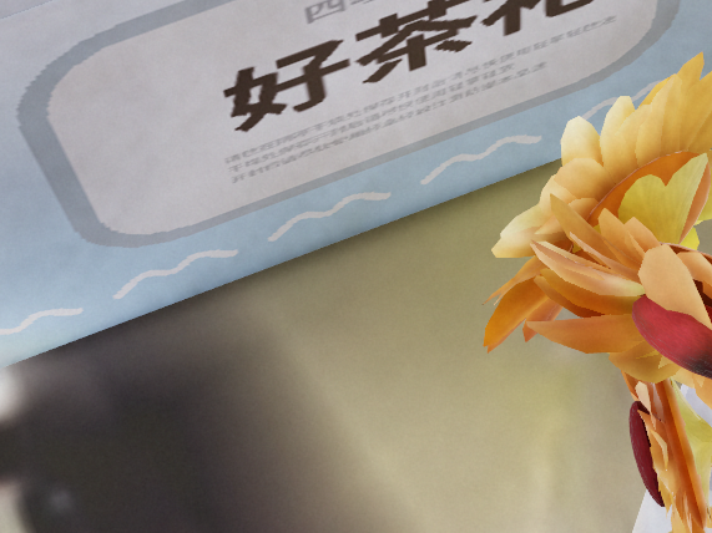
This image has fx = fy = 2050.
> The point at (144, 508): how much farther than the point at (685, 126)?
Roughly 0.313 metres.
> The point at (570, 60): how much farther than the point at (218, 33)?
Roughly 0.106 metres.
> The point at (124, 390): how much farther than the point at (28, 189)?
Roughly 0.117 metres.
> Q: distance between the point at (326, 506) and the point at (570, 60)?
Roughly 0.184 metres.
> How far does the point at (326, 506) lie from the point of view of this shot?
Roughly 0.743 metres.
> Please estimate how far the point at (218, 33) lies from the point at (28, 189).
Roughly 0.089 metres.
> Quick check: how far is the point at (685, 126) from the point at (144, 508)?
Roughly 0.366 metres.
